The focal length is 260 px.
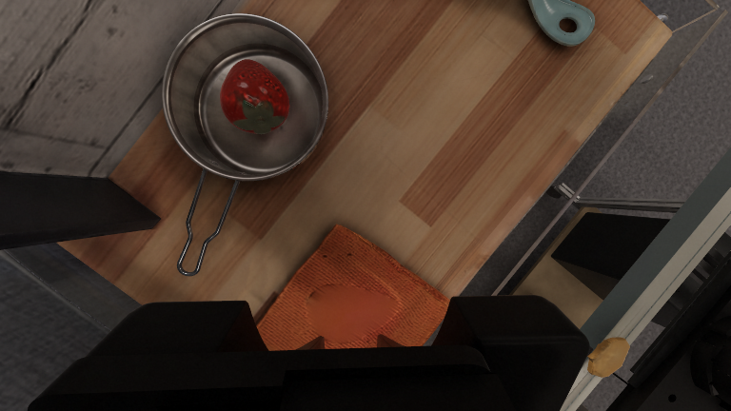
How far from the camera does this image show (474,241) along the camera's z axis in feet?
0.64

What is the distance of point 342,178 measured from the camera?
0.19 m

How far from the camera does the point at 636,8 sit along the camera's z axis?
0.19 meters

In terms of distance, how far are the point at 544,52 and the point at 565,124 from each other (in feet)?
0.18

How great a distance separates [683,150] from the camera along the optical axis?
2.670 feet

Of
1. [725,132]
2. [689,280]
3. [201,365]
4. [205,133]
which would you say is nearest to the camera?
[201,365]

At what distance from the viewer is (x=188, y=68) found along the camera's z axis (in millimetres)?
164

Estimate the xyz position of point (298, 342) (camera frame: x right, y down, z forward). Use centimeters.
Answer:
(-4.8, 9.7, 18.6)

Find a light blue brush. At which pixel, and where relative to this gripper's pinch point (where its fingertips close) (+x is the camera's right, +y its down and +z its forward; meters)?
[546,14], offset (0.137, -0.212, 0.037)

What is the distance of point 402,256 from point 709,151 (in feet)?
4.05

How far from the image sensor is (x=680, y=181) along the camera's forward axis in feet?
2.68

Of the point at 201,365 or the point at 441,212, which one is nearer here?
the point at 201,365

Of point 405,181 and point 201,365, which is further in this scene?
point 405,181

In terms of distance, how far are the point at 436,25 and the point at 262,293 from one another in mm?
230

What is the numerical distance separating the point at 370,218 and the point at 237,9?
17.3 cm

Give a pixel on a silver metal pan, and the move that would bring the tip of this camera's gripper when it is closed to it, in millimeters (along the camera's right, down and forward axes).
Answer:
(266, 159), offset (-62, -110, 37)

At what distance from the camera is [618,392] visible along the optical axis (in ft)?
2.78

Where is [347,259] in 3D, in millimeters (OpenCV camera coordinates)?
(-12, 38, 184)

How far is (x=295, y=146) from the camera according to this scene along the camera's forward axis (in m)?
0.18

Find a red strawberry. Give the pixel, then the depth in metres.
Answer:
[253,104], 0.147 metres
